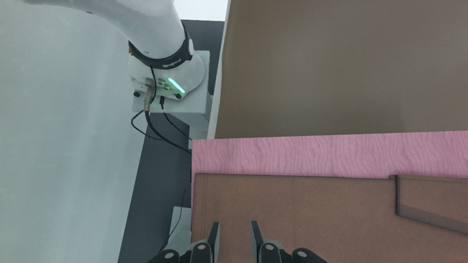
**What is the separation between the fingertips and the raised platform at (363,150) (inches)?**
8.5 inches.

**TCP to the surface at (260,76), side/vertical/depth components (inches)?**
About 2.4 inches right, 9.7 inches up and 7.5 inches forward.

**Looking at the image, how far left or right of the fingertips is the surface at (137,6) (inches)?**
My estimate is 5.4 inches left.

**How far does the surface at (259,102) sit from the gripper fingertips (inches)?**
Close to 10.6 inches.

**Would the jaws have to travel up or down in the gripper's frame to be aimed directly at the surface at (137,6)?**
For pointing at the surface at (137,6), the required vertical shift in the gripper frame is up.

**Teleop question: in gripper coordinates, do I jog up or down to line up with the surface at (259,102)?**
In the gripper frame, pointing straight at the surface at (259,102) requires the gripper to move up.

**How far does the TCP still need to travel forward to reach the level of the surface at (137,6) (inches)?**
Approx. 1.7 inches.

